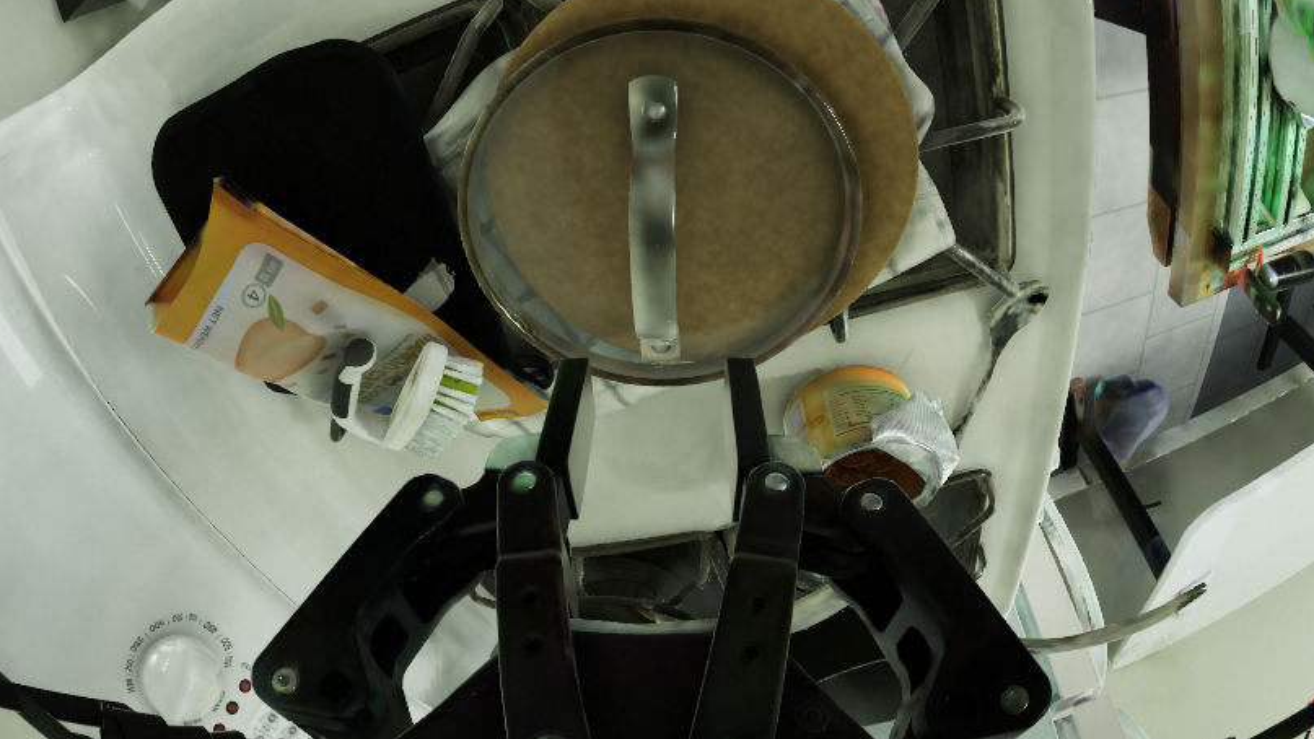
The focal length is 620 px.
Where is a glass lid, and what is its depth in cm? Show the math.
Position in the image: (586, 186)
Opposite edges: (462, 162), (858, 242)
Size in the image = √((858 − 462)² + (242 − 162)²) = 404 px
True size ≈ 16.3 cm
Distance = focal length × true size ÷ size in the image = 620 × 16.3 ÷ 404 = 25.0 cm
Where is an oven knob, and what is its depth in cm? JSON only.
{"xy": [194, 677], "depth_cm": 21.3}
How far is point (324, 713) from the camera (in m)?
0.073
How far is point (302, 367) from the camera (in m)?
0.270
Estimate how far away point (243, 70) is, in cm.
26.0
